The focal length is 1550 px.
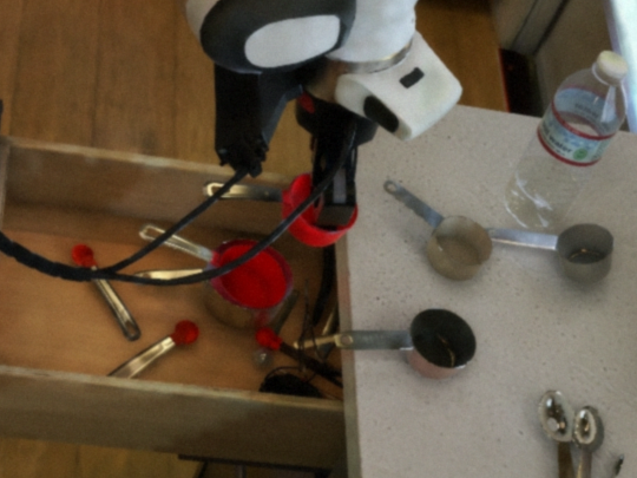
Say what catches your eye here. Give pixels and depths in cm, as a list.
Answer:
- silver measuring spoons (585,419): 134.7 cm
- medium measuring cup (429,342): 136.3 cm
- clear plastic water bottle (573,148): 138.6 cm
- red measuring spoon (111,301): 147.2 cm
- beige measuring cup (450,257): 139.1 cm

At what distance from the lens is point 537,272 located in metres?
1.449

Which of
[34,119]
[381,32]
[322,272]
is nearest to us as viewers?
[381,32]

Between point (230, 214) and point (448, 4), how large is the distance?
1.600 meters

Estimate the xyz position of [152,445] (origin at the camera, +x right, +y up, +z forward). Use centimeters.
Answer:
(-15.1, -18.8, 141.0)

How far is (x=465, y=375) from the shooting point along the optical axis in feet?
4.440

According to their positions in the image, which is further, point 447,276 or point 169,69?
point 169,69

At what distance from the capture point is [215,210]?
1549 mm

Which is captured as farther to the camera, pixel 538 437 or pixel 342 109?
pixel 538 437

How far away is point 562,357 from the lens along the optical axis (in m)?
1.396

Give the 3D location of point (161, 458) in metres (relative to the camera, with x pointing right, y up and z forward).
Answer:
(-0.232, -0.323, 2.272)

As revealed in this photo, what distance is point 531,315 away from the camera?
141.5cm

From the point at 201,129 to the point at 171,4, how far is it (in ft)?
0.986

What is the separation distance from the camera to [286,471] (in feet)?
5.225

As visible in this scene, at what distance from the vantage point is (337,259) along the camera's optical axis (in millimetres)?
1431

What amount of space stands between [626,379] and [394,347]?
0.235 metres

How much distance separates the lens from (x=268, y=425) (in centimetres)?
139.0

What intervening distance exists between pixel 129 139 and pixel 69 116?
0.109 meters
